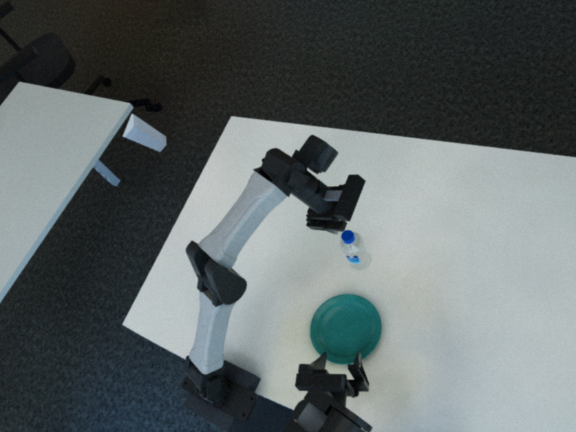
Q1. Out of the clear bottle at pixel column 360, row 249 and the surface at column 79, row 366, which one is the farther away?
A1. the surface at column 79, row 366

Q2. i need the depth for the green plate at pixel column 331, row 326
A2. 1.32 m

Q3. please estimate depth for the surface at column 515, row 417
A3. 1.10 m

